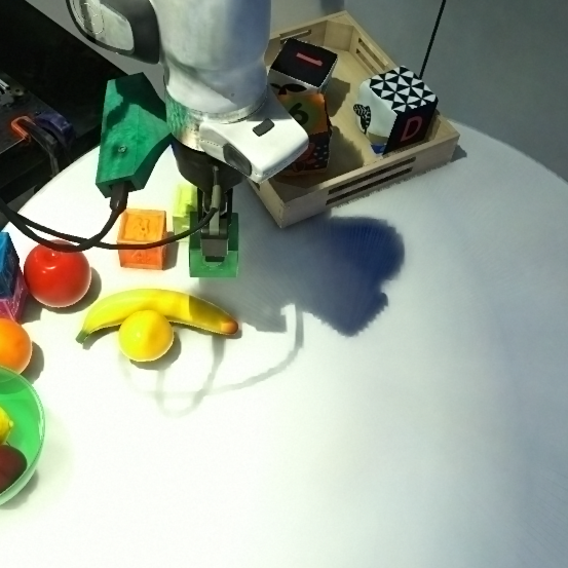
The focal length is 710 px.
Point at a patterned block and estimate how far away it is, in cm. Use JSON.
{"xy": [390, 103], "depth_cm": 95.6}
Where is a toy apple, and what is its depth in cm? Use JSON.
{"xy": [52, 270], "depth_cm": 78.8}
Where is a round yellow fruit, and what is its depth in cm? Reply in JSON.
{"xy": [149, 340], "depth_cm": 77.2}
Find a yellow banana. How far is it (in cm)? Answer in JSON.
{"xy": [194, 308], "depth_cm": 81.6}
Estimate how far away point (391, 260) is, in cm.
91.4
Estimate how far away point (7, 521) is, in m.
0.707
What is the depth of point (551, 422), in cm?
80.6
